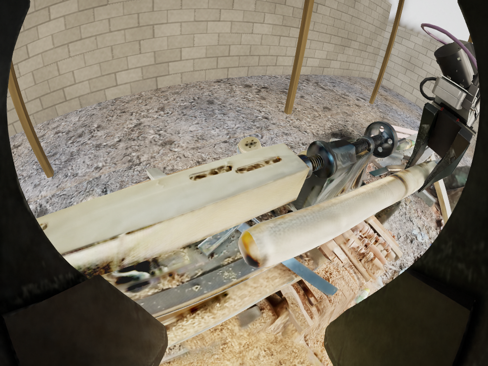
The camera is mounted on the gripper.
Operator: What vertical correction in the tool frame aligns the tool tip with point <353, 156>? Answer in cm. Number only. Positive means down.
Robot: -13.5
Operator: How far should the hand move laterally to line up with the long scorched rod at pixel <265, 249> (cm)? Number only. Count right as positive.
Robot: 1.3
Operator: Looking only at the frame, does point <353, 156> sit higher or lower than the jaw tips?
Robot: Higher
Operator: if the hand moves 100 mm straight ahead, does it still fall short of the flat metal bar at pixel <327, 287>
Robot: Yes
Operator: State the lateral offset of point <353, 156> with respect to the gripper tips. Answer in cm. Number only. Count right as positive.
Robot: 21.6
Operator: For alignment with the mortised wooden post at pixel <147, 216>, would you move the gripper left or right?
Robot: left
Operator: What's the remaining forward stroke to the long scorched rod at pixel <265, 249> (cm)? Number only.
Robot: 5.3
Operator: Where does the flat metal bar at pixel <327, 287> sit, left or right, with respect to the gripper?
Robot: right
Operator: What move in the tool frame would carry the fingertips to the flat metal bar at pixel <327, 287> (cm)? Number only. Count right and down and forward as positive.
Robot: [16.1, 11.9, 31.0]
